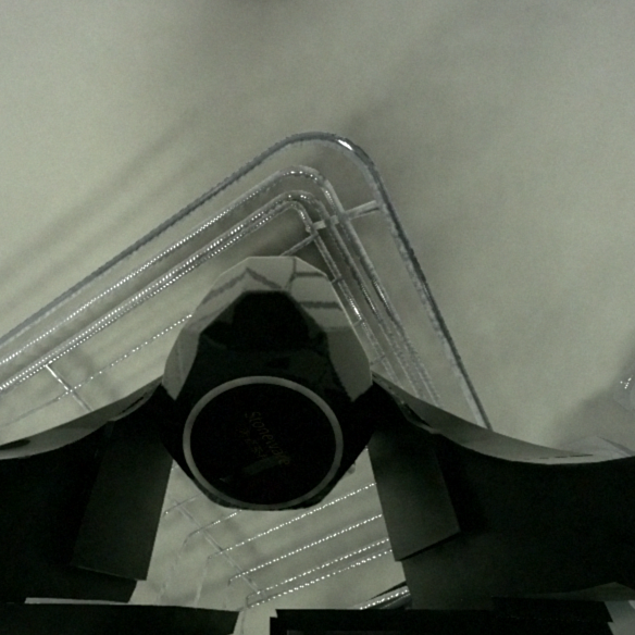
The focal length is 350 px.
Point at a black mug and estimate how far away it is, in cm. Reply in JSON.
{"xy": [261, 385], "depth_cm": 9.4}
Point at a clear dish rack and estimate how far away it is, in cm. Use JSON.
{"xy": [88, 331], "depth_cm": 18.6}
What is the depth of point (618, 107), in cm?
19.2
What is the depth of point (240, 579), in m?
0.338
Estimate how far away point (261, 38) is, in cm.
18.3
